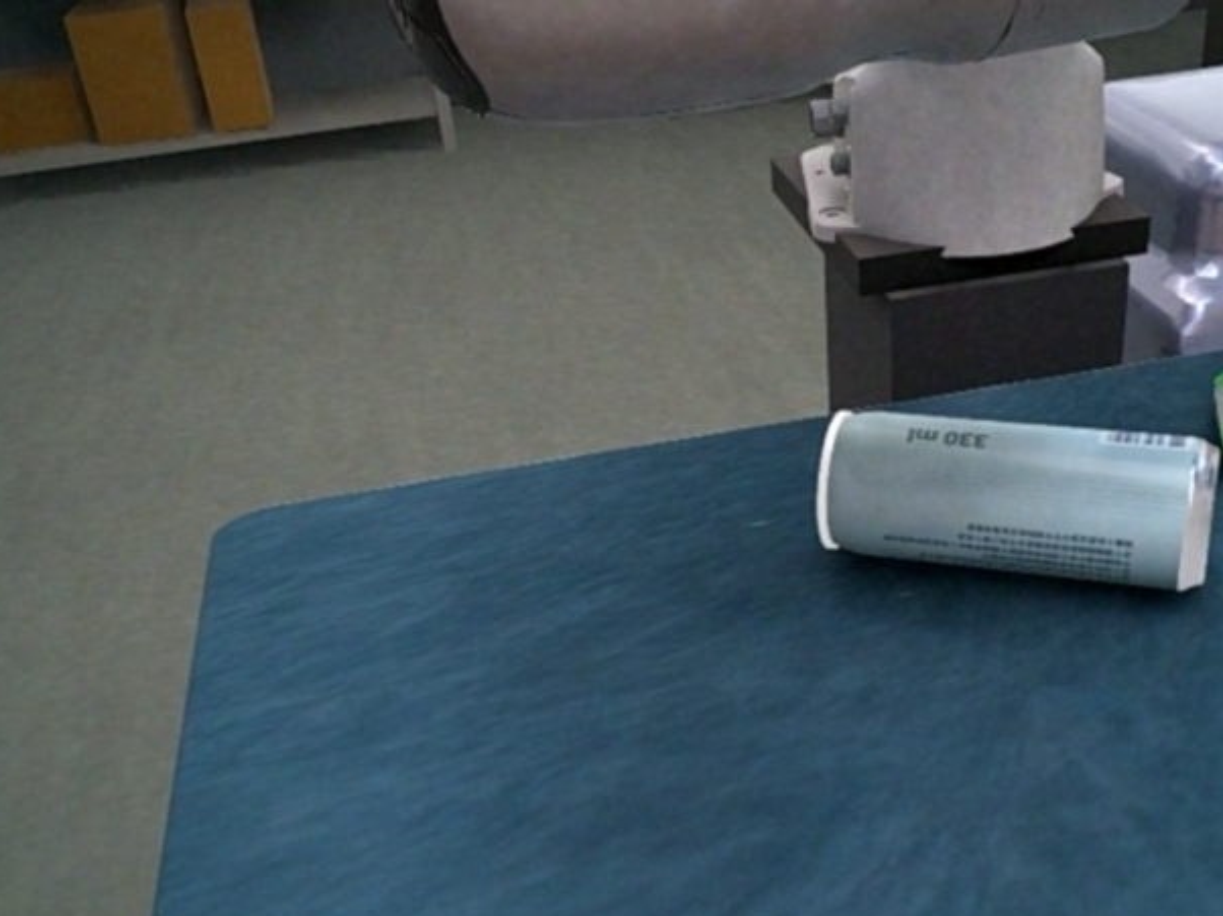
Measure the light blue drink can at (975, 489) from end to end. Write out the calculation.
Real size: about 14.1 cm
Edges: (818, 471), (1212, 516)
Size in the image = sqrt((1212 - 818)^2 + (516 - 471)^2) = 397 px
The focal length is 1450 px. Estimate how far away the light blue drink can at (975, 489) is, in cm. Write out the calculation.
Depth = focal length * real size / size in the image = 1450 * 14.1 / 397 = 51.5 cm
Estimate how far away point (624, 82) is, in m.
0.300
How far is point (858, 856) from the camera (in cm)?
43.1
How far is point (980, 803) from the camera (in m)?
0.447
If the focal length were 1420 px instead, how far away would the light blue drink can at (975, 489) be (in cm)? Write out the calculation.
Depth = focal length * real size / size in the image = 1420 * 14.1 / 397 = 50.4 cm
